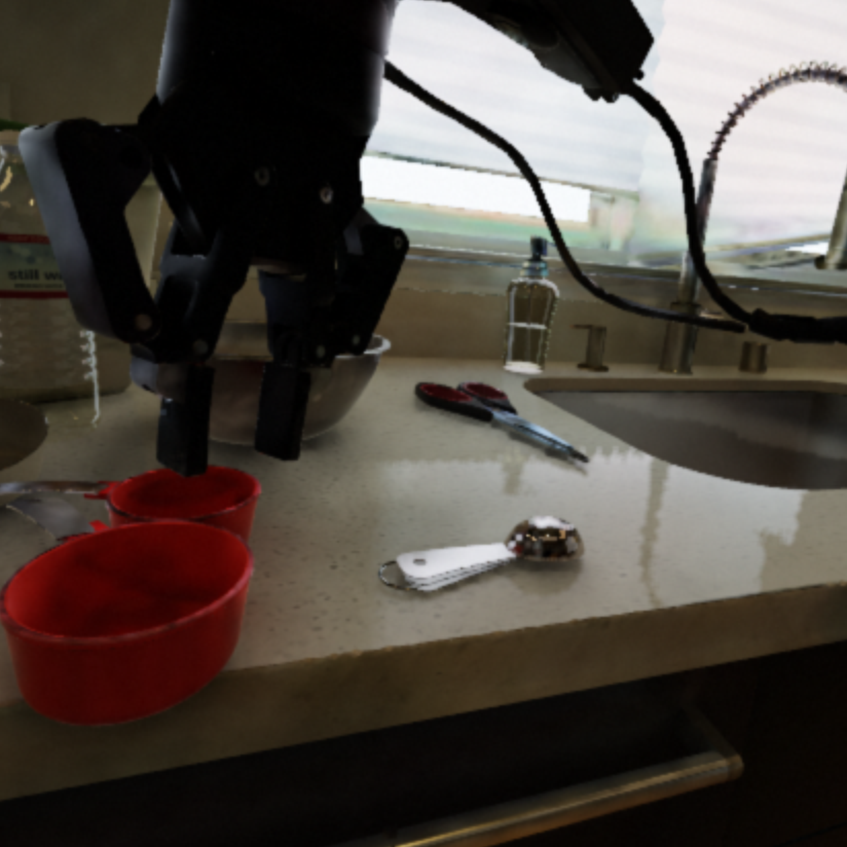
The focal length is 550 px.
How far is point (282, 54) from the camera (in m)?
0.158
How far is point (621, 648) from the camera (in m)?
0.241
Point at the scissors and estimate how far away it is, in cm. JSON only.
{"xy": [459, 397], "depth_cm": 57.2}
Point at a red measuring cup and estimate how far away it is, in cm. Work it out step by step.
Location: (83, 603)
Edge pixels: (97, 725), (132, 524)
Apparent size = sqrt((132 - 97)^2 + (725 - 524)^2) = 204 px
Actual size ≈ 7.2 cm
Distance from the camera = focal length * actual size / apparent size = 550 * 7.2 / 204 = 19.4 cm
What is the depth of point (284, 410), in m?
0.210
